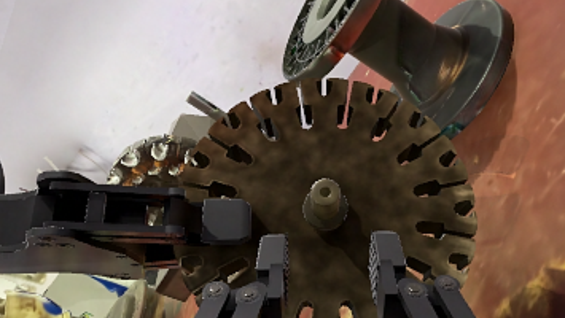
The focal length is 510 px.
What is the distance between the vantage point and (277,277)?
0.496ft

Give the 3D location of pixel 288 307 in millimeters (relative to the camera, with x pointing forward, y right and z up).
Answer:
(205, 3, -60)

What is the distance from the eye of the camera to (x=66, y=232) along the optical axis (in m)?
0.19

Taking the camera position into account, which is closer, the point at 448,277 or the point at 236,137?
the point at 448,277

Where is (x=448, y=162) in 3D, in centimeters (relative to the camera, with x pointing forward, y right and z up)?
(23.5, 7.8, -0.2)

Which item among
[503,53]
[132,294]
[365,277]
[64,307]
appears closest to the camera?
[365,277]

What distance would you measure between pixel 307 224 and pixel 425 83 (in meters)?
0.22

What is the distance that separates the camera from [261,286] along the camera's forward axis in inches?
5.84

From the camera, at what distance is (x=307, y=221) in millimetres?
216

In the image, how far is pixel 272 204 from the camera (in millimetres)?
222

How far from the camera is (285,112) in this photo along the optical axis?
0.781 ft

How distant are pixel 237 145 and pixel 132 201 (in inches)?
2.03

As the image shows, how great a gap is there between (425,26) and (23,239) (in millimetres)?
303

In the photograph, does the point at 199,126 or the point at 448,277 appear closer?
the point at 448,277

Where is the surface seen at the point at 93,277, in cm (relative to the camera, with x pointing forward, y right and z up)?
(104.4, -37.2, -23.5)

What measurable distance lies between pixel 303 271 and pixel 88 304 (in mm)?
1018

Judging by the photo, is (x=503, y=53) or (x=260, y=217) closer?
(x=260, y=217)

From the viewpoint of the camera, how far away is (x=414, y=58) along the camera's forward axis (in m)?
0.38

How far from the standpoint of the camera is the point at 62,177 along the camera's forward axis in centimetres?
19.7

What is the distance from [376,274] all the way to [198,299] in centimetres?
8.6

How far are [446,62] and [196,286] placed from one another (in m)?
0.27

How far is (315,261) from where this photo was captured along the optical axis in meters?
0.21

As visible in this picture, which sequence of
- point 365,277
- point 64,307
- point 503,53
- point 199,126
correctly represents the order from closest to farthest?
point 365,277, point 503,53, point 199,126, point 64,307
